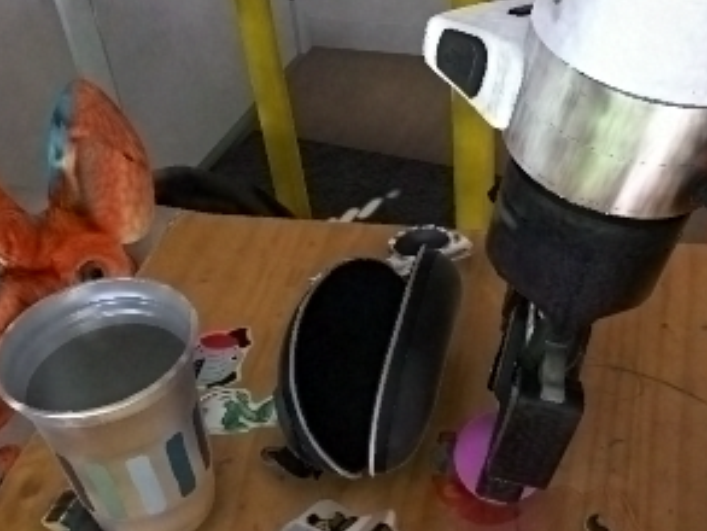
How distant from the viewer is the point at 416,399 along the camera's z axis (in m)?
0.49

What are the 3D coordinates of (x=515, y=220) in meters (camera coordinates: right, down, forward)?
(0.064, -0.017, 0.380)

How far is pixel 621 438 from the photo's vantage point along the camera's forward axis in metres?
0.53

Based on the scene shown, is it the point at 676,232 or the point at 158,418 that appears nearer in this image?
the point at 676,232

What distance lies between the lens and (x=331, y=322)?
2.008 ft

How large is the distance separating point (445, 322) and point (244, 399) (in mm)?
142

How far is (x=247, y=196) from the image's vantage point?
1.60m

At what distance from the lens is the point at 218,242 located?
0.72m

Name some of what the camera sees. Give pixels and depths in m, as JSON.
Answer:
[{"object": "black case", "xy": [365, 372], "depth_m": 0.587}, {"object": "silver cup", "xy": [109, 426], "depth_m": 0.428}]

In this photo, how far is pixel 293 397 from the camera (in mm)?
510

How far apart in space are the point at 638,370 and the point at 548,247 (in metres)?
0.23

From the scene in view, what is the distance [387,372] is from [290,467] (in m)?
0.08

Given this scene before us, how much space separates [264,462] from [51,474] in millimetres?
126

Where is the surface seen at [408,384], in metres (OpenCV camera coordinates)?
(0.029, 0.063, 0.492)

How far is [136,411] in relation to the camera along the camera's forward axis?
0.43 metres

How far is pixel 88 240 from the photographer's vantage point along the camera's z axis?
1.31 meters
